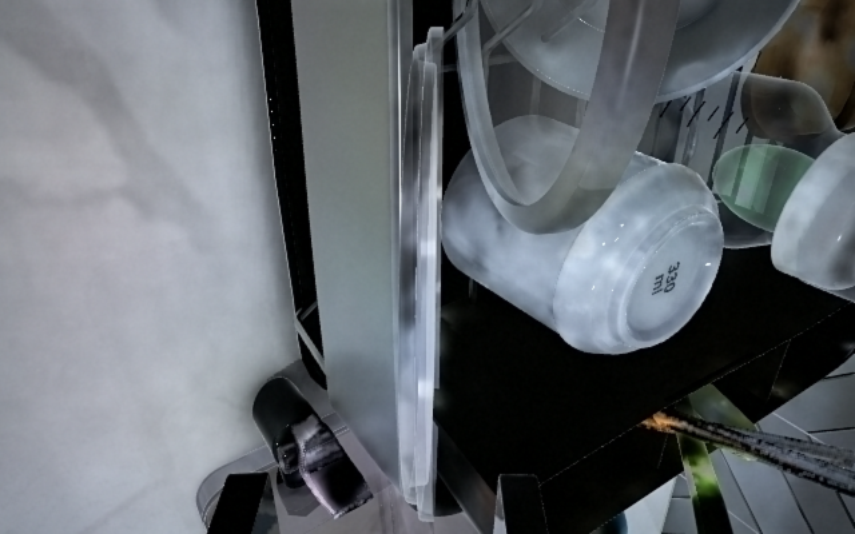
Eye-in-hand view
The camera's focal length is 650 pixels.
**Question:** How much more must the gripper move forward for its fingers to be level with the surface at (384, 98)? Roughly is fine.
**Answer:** 9 cm.

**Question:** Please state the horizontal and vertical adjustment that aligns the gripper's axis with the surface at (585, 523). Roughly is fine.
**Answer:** Right 8 cm and down 13 cm.

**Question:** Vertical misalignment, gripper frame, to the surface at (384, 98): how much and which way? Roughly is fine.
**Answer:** Up 5 cm.

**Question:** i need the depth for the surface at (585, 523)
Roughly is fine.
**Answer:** 28 cm.

